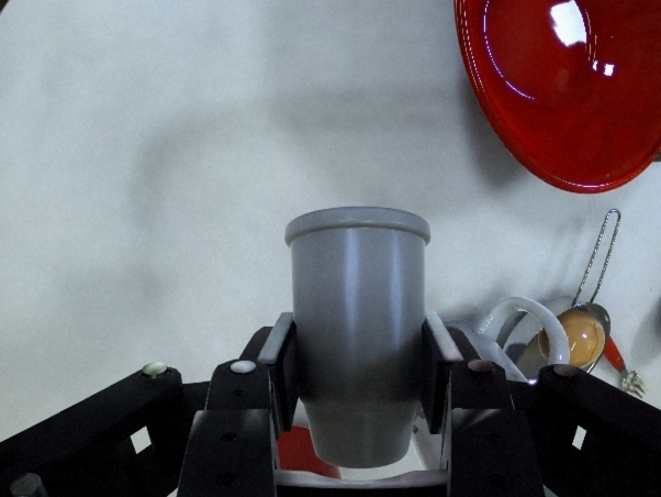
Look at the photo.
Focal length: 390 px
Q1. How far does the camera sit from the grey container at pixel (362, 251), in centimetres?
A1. 10.1

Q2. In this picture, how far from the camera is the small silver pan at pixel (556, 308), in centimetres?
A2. 24.1

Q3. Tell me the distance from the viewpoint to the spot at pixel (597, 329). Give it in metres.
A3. 0.230

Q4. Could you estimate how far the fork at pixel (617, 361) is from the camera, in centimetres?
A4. 29.5

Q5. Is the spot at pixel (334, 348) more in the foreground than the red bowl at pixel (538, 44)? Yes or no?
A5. yes

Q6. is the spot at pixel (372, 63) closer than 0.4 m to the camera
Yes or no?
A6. yes

